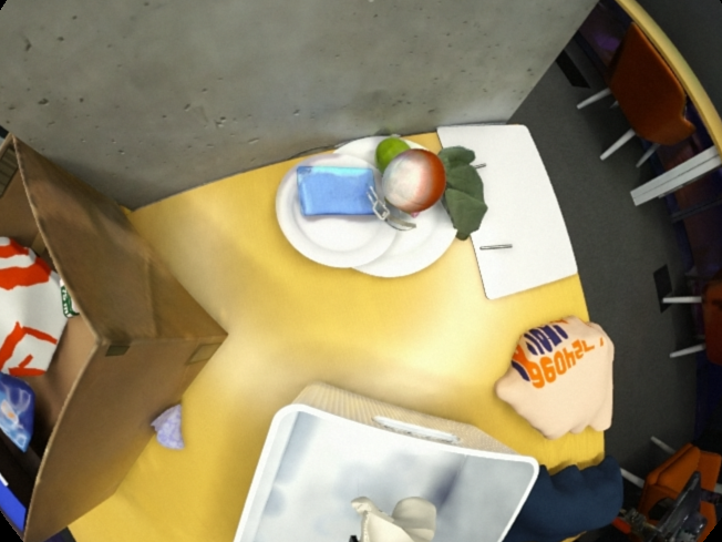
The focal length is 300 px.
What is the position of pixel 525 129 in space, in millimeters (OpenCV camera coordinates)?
(322, -275, 488)

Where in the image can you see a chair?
(649,105)

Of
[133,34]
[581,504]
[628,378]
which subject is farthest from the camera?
[628,378]

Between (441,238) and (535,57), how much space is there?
315 millimetres

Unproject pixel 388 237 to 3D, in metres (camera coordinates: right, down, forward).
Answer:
(0.038, -0.047, 0.425)

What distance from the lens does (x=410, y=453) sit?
15.16 inches

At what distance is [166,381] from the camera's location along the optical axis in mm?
298

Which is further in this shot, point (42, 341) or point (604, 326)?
point (604, 326)

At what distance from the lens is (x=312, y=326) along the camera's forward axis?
1.372ft

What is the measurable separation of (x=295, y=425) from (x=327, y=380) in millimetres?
83

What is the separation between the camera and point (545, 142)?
133.9 centimetres

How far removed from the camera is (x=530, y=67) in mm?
330

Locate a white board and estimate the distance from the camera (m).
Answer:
(526,220), 0.456 m

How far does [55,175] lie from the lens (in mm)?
242

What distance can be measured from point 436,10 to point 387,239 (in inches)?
11.92

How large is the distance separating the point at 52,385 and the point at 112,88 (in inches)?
18.15

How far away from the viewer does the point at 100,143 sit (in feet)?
0.836

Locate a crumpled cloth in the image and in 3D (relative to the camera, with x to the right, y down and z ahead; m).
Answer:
(561, 384), at (0.297, 0.170, 0.361)

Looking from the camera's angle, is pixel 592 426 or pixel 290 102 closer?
pixel 290 102

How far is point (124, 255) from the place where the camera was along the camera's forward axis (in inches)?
11.84

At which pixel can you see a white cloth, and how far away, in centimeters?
(393, 535), 23.8 centimeters
